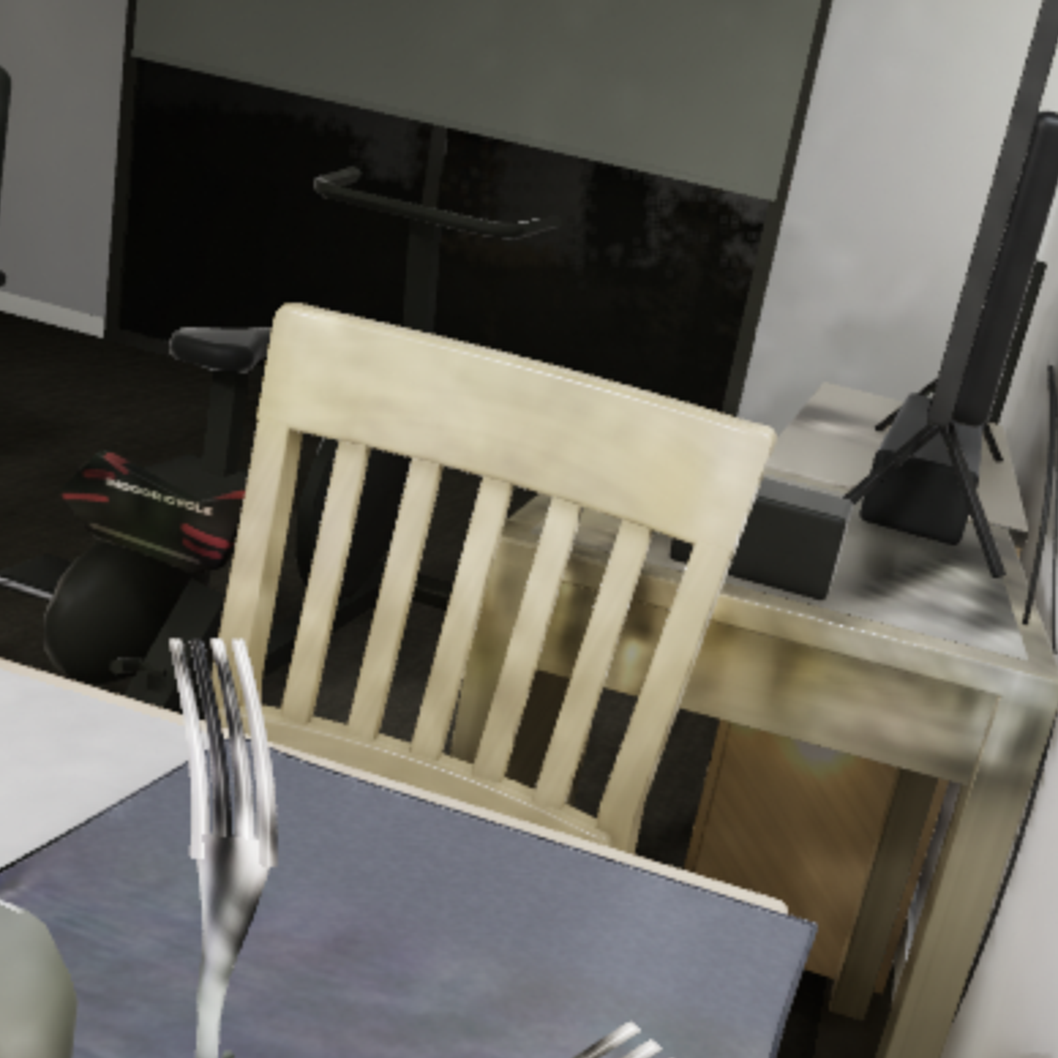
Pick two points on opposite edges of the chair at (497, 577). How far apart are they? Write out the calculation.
Real span ≈ 40.3 cm
Edges: (243, 499), (703, 641)
Span in the image = √((703 - 243)² + (641 - 499)²) = 481 px
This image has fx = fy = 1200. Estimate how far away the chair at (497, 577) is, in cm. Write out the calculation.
Distance from the camera = focal length · real span / span in the image = 1200 · 40.3 / 481 = 100.5 cm
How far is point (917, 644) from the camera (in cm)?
103.8
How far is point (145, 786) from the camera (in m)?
0.54
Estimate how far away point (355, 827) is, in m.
0.54
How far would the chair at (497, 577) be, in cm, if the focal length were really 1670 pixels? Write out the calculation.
Distance from the camera = focal length · real span / span in the image = 1670 · 40.3 / 481 = 139.9 cm
